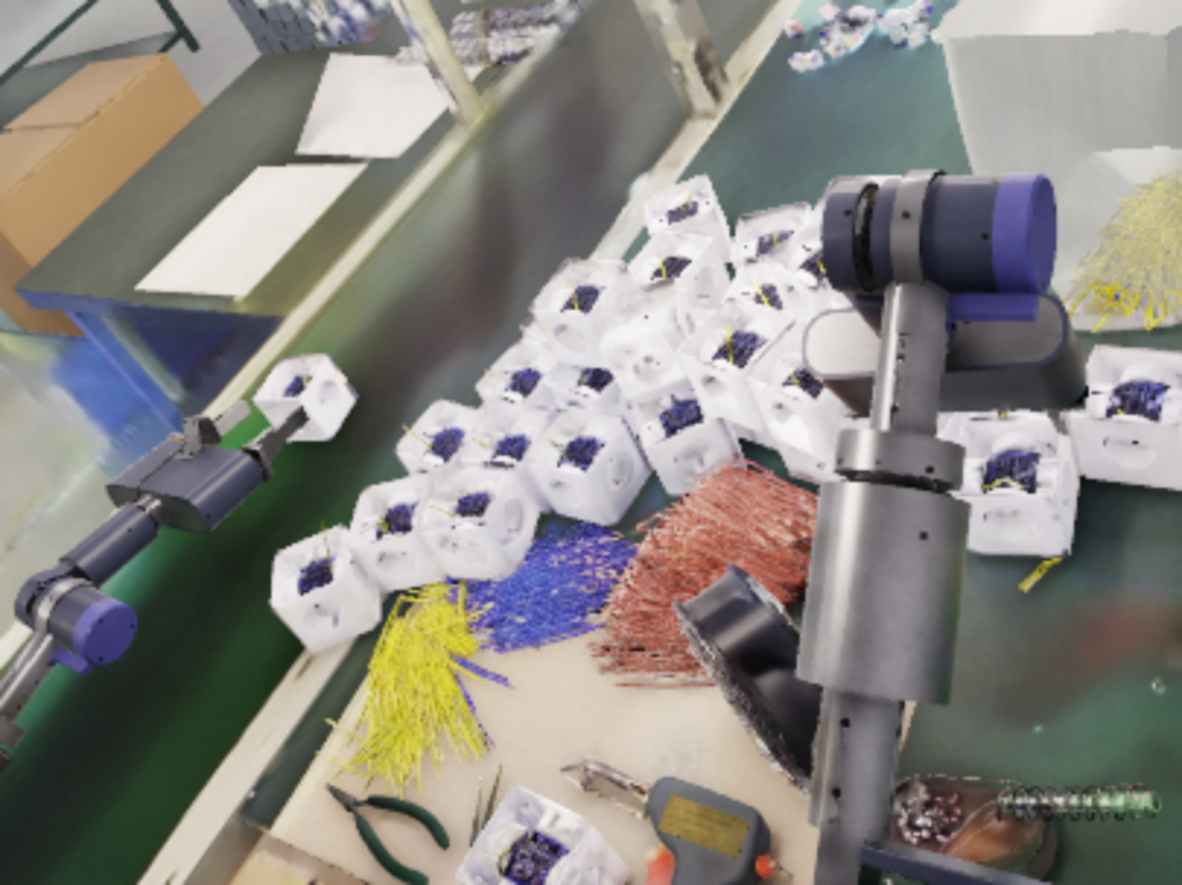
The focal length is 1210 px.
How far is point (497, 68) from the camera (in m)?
2.001
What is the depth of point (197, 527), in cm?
122.9
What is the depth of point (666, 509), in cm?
108.4
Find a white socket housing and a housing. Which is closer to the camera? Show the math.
White socket housing: pixel (334, 588), depth ≈ 112.1 cm
Housing: pixel (453, 427), depth ≈ 124.4 cm
Comparison: 112.1 < 124.4
Answer: white socket housing
